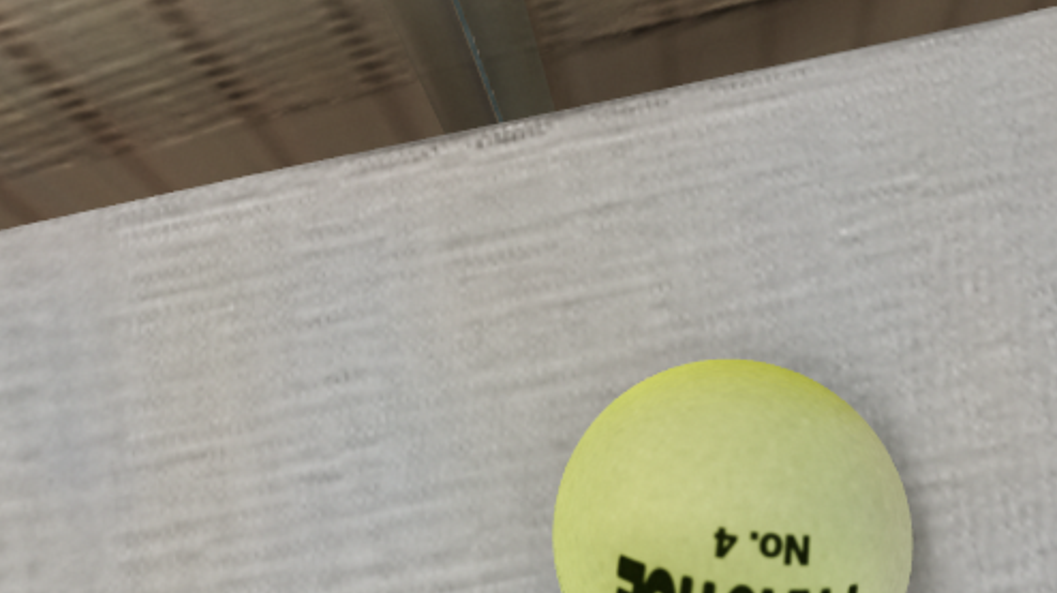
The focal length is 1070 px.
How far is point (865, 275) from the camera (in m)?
0.251
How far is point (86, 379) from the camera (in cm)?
26.7
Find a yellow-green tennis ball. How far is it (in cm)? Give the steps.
Location: (713, 499)
Opposite edges: (552, 540), (911, 540)
Span in pixels = 911 - 552 = 359 px
True span ≈ 6.1 cm
Distance = focal length · true span / span in pixels = 1070 · 6.1 / 359 = 18.2 cm
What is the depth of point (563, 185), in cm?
26.8
